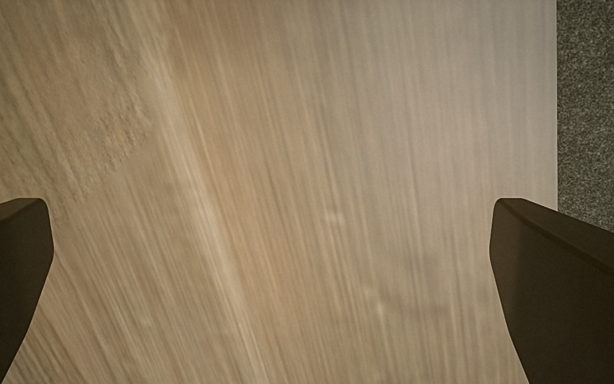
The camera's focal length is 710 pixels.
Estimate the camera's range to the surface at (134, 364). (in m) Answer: The camera is 0.313 m from the surface at (134, 364).
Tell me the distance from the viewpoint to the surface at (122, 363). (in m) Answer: I'd estimate 0.314 m.
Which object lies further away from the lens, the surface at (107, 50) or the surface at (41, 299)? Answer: The surface at (41, 299) is deeper.
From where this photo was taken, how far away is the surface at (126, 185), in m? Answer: Roughly 0.253 m.
